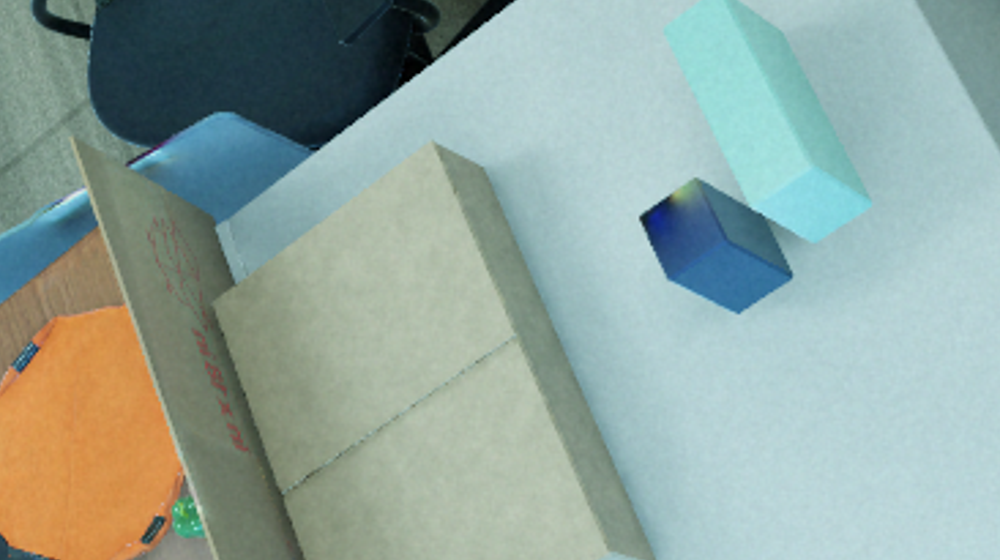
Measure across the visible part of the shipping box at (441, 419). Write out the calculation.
Real size: about 34.1 cm
Edge pixels: (278, 491), (570, 363)
Apparent size = sqrt((570 - 278)^2 + (491 - 363)^2) = 319 px
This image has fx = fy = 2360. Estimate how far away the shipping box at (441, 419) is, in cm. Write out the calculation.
Distance = focal length * real size / apparent size = 2360 * 34.1 / 319 = 252.3 cm
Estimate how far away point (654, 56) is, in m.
2.458
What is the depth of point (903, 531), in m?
2.194
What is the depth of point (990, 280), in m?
2.189
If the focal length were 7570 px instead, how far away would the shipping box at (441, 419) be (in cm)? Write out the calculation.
Distance = focal length * real size / apparent size = 7570 * 34.1 / 319 = 809.2 cm
